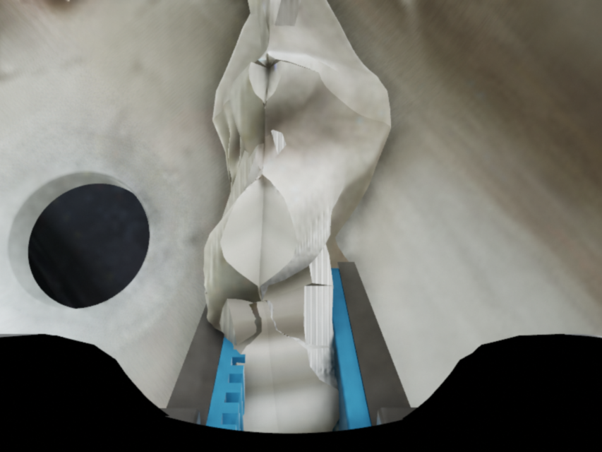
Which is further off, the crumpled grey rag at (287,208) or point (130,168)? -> Point (130,168)
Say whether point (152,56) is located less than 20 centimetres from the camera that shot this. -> Yes
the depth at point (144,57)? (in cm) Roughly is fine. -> About 13 centimetres
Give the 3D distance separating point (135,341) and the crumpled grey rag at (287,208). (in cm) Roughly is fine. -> About 6 centimetres
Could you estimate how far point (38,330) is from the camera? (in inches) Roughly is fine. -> About 5 inches
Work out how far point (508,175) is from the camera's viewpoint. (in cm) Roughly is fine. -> About 12 centimetres
